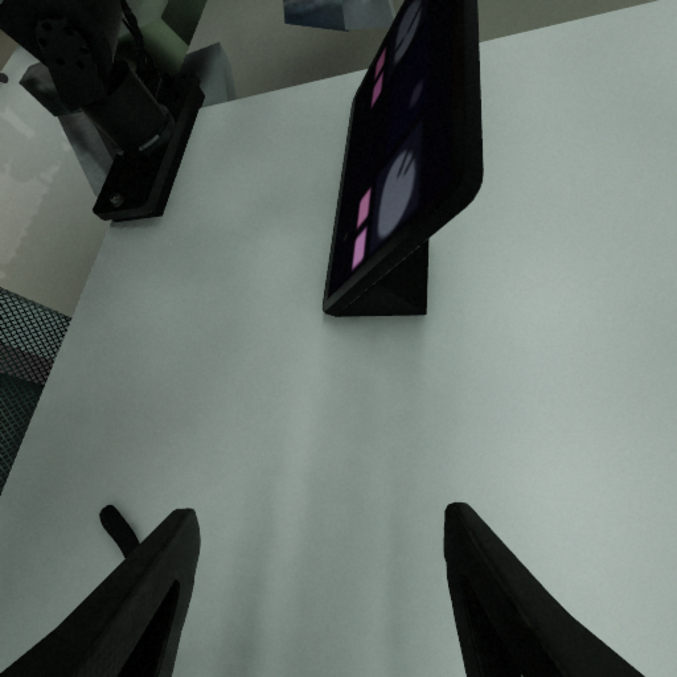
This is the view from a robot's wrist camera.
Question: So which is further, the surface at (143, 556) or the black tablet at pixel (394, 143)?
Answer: the black tablet at pixel (394, 143)

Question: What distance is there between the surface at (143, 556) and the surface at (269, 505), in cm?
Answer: 17 centimetres

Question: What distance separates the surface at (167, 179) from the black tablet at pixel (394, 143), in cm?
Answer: 27 centimetres

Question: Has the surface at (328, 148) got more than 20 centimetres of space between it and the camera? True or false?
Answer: true

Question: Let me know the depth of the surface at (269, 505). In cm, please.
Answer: 23 centimetres

